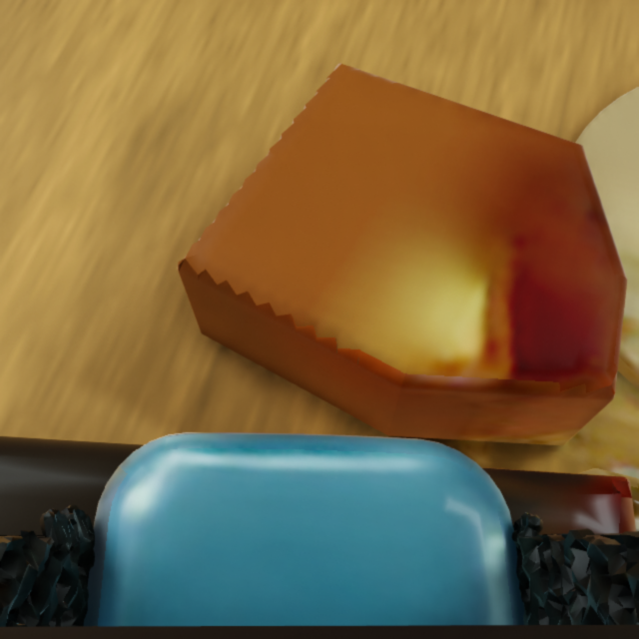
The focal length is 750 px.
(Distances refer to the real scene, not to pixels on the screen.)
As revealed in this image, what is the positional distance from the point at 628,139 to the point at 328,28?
0.369ft

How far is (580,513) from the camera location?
0.138m

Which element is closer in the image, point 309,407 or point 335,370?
point 335,370

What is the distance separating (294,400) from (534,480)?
87 mm

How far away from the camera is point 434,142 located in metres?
0.198

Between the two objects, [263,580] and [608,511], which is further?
[608,511]

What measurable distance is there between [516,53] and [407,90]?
85mm

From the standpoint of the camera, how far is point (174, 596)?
86mm

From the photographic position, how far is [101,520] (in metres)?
0.092

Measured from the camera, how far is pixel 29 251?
0.236 m

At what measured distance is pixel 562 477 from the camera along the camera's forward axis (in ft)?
0.473

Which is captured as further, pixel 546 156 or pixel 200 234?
pixel 200 234

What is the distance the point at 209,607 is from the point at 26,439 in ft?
0.257

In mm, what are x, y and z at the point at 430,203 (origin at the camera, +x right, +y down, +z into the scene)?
(28, -29, 190)

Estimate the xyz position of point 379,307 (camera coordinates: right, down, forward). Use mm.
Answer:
(14, -3, 178)

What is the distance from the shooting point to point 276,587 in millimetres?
86

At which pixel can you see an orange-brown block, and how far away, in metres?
(399, 252), 0.184 metres

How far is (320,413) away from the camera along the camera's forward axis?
0.213 metres
